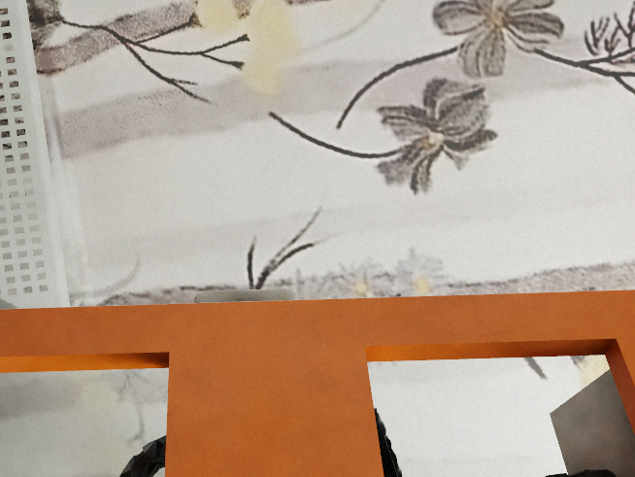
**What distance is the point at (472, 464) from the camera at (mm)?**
About 675 millimetres.

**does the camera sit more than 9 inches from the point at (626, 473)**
No.

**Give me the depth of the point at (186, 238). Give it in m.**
About 0.688 metres.

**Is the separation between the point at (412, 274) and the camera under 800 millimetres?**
Yes.

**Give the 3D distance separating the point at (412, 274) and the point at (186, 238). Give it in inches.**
About 8.1 inches.

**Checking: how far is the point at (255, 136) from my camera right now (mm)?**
About 679 millimetres.

